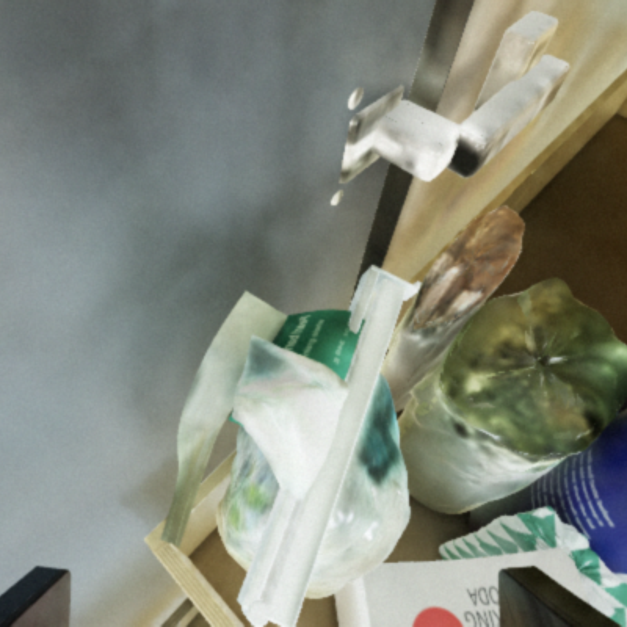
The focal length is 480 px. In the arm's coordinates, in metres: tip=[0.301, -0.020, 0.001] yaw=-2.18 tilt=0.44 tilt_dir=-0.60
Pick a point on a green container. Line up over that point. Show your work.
Green container: pixel (563, 369)
Where the gripper would land: (279, 592)
Offset right in the picture ≈ 0.132 m
Offset up in the picture ≈ 0.089 m
Picture right, in the arm's axes = (cos(yaw), sin(yaw)) = (cos(-2.18), sin(-2.18)) = (-0.572, -0.820)
Picture up, in the arm's axes = (-sin(yaw), cos(yaw)) = (0.820, -0.572)
Move = offset right * picture right + offset up * picture up = 0.132 * (-0.572, -0.820) + 0.089 * (0.820, -0.572) = (-0.003, -0.159) m
Goal = tip + move = (0.301, -0.020) + (-0.003, -0.159) = (0.298, -0.179) m
Length of the move = sqrt((-0.003)^2 + (-0.159)^2) = 0.159 m
Lined up before moving (within 0.02 m)? 0.159 >= 0.02, so no
